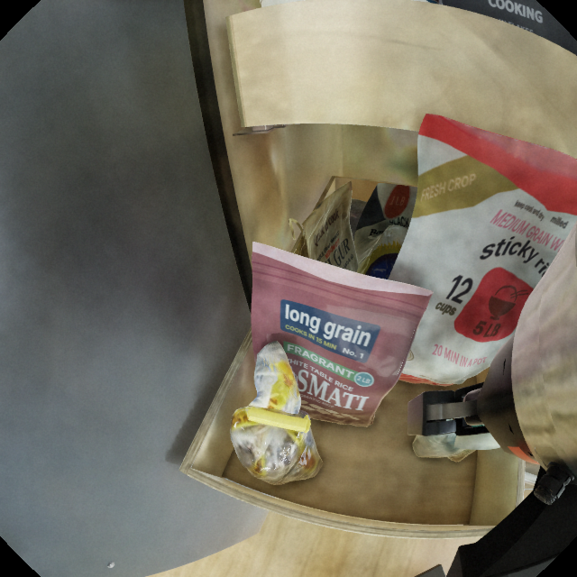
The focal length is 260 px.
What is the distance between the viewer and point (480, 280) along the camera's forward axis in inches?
6.36

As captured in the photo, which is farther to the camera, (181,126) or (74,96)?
(181,126)

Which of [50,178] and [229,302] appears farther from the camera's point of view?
[229,302]

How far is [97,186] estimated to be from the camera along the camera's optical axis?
0.109 metres

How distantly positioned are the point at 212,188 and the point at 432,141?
0.174 m

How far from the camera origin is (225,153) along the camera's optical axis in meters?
0.206

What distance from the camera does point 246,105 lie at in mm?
176

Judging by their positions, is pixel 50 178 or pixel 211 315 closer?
pixel 50 178

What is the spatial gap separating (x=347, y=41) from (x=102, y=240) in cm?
20.5

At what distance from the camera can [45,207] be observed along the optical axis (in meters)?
0.083

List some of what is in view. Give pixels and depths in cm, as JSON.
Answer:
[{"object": "basmati rice bag", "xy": [327, 329], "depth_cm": 21.0}, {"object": "beige bag", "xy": [327, 231], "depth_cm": 32.6}, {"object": "clipped snack bag", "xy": [273, 430], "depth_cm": 21.3}]

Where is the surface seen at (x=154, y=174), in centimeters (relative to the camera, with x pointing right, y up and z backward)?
(-8.8, 7.5, -14.6)

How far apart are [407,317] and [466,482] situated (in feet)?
0.818

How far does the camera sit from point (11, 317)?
0.073 meters

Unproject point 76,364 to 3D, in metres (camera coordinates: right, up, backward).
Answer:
(-0.124, -0.044, -0.113)

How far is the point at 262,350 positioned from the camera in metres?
0.232

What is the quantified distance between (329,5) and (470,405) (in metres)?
0.273

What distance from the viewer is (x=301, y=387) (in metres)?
0.255
